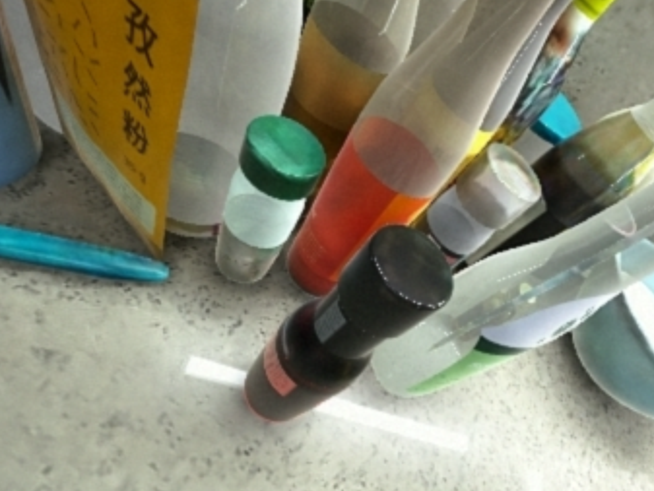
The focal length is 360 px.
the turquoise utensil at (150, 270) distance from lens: 23.9 cm
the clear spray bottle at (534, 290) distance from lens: 16.5 cm
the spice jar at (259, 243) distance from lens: 22.6 cm
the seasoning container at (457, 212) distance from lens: 25.5 cm
